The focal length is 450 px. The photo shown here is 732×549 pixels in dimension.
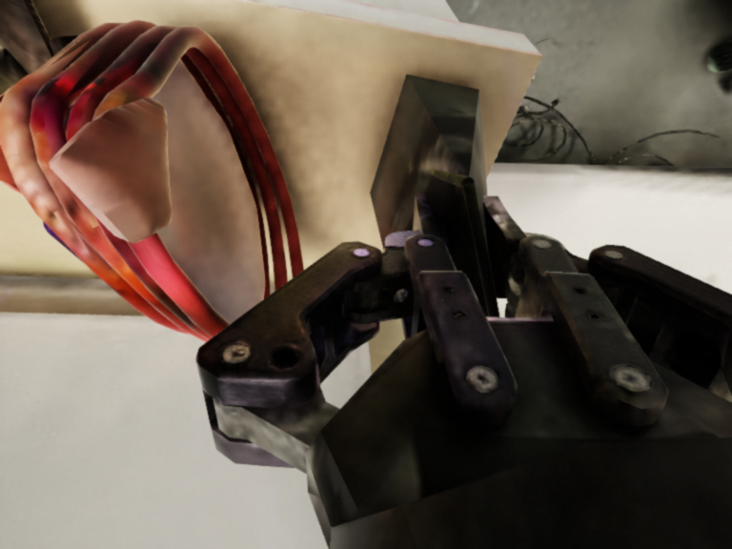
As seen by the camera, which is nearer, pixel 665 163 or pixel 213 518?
pixel 213 518

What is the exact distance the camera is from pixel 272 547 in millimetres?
189

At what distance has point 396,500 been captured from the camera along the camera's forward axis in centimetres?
6.5

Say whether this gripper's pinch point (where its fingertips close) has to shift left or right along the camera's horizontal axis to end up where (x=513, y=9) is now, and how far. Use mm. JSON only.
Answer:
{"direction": "right", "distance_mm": 299}

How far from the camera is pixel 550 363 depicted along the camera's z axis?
0.090 m

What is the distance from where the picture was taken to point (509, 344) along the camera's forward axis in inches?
3.76

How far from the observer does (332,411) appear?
8.7cm

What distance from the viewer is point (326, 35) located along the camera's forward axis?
20.0 centimetres

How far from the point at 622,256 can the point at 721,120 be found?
1553 millimetres

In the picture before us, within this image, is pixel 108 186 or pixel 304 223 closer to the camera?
pixel 108 186

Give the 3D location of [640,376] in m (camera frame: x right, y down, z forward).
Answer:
(0.047, 0.017, 0.078)

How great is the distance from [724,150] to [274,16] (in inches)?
64.34

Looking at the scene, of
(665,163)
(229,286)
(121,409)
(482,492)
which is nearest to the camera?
(482,492)

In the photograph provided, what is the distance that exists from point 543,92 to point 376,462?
1299mm

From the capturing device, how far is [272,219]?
0.784ft

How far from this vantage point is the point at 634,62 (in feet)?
3.739

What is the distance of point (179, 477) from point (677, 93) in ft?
4.849

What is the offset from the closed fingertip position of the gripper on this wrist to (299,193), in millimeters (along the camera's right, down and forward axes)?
(-71, -25, 87)

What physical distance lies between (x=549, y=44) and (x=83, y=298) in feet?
3.815

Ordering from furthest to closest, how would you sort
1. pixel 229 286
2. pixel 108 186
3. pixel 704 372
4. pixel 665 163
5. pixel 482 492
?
pixel 665 163, pixel 229 286, pixel 704 372, pixel 108 186, pixel 482 492

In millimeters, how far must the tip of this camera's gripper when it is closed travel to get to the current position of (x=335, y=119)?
94

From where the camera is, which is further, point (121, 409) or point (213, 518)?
point (121, 409)

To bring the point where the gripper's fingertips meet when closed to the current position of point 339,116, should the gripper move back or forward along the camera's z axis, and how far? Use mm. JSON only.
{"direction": "forward", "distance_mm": 55}

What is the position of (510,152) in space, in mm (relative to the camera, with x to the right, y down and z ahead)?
(414, -348, 1302)

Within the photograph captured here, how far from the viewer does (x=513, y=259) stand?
135 mm

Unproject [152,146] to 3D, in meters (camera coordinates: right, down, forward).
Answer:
(-0.047, -0.028, 0.101)

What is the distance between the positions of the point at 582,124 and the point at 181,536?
1.367 m
